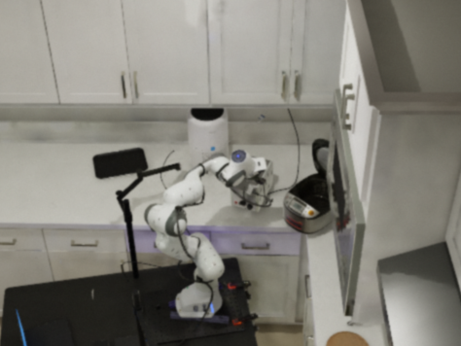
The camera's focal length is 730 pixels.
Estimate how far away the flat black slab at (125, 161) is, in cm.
413.7
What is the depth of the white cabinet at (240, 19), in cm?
338.6
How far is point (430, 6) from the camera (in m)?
2.51
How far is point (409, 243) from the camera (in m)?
2.40
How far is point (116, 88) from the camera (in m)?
3.69
